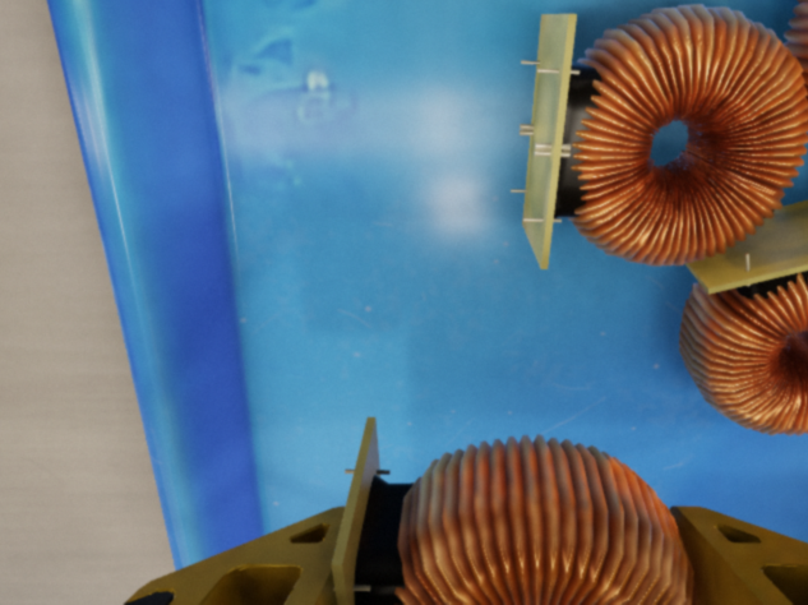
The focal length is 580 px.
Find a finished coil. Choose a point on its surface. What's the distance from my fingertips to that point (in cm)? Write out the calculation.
Where the fingertips would meet: pixel (515, 527), depth ~ 10.9 cm
Finished coil: pixel (665, 81), depth ~ 11.2 cm
Forward = object depth - fingertip depth = 11.2 - 10.9 = 0.3 cm
Right of the fingertips ~ 2.9 cm
Down from the fingertips ~ -8.5 cm
Distance = sqrt(forward**2 + right**2 + down**2) = sqrt(0.3**2 + 2.9**2 + (-8.5)**2) = 9.0 cm
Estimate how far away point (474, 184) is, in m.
0.15
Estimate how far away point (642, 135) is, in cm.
11.8
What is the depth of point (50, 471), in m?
0.20
